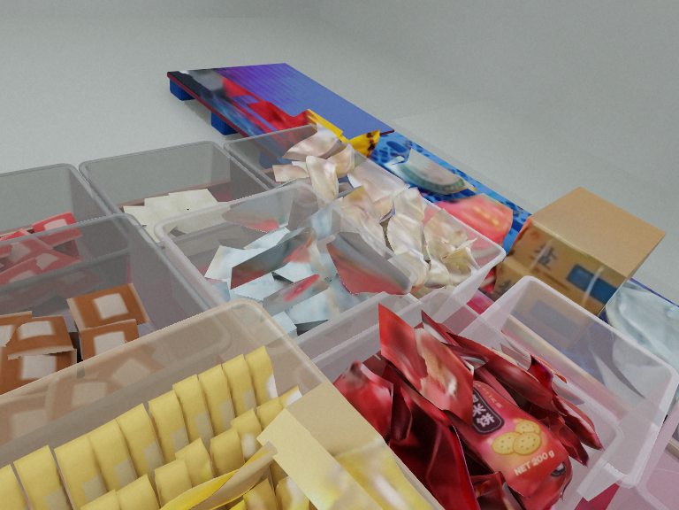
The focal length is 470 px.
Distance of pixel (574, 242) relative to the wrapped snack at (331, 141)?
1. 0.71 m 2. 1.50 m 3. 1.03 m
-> 3
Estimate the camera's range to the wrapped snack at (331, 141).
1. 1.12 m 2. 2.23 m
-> 1
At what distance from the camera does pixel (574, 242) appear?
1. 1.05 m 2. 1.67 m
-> 2
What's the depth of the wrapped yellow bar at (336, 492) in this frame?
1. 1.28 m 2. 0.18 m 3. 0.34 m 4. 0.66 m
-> 3
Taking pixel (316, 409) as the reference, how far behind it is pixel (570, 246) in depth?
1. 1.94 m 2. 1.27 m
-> 2
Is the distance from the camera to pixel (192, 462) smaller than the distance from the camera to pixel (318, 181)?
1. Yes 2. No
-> 1
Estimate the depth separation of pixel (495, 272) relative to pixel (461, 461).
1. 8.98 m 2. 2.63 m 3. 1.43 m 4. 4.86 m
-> 3
